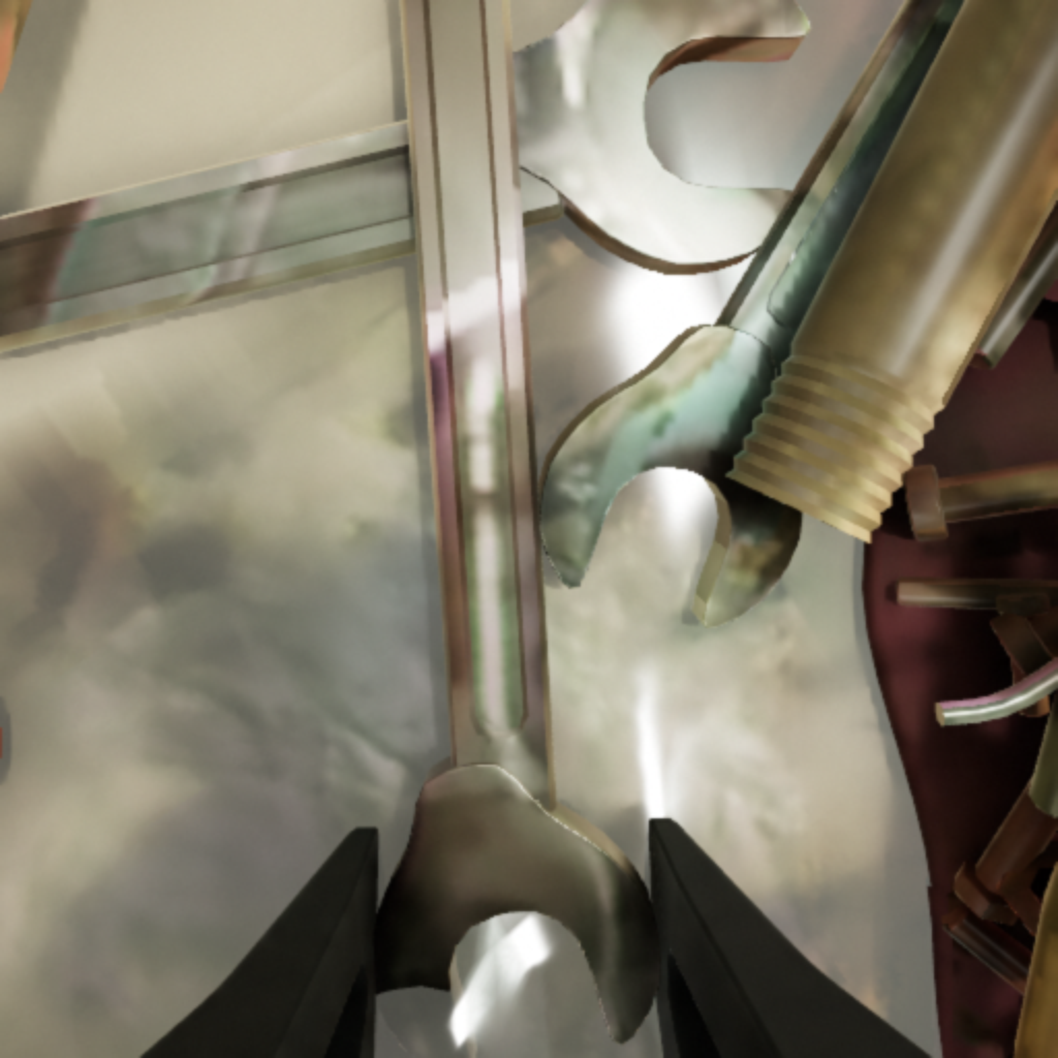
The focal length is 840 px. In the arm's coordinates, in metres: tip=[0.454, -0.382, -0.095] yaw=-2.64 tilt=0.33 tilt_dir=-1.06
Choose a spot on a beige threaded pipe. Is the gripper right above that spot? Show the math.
Beige threaded pipe: at (1003, 73)
Spot straight below the gripper: (514, 844)
Error right in the picture ≈ 0.046 m
Error up in the picture ≈ 0.084 m
Picture right, in the arm's axes = (cos(yaw), sin(yaw)) = (cos(-2.64), sin(-2.64)) = (-0.877, -0.481)
Picture up, in the arm's axes = (-sin(yaw), cos(yaw)) = (0.481, -0.877)
Move = error right * picture right + error up * picture up = 0.046 * (-0.877, -0.481) + 0.084 * (0.481, -0.877) = (0.000, -0.096) m
Target = tip + move = (0.454, -0.382) + (0.000, -0.096) = (0.454, -0.478) m
Length of the move = sqrt(0.000^2 + (-0.096)^2) = 0.096 m
Lined up (within 0.02 m)? 0.096 >= 0.02, so no
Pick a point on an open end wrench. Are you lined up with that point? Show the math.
Open end wrench: at (255, 234)
Spot straight below the gripper: (514, 844)
Error right in the picture ≈ -0.028 m
Error up in the picture ≈ 0.076 m
Picture right, in the arm's axes = (cos(yaw), sin(yaw)) = (cos(-2.64), sin(-2.64)) = (-0.877, -0.481)
Picture up, in the arm's axes = (-sin(yaw), cos(yaw)) = (0.481, -0.877)
Move = error right * picture right + error up * picture up = -0.028 * (-0.877, -0.481) + 0.076 * (0.481, -0.877) = (0.061, -0.053) m
Target = tip + move = (0.454, -0.382) + (0.061, -0.053) = (0.515, -0.435) m
Length of the move = sqrt(0.061^2 + (-0.053)^2) = 0.081 m
Lined up (within 0.02 m)? 0.081 >= 0.02, so no
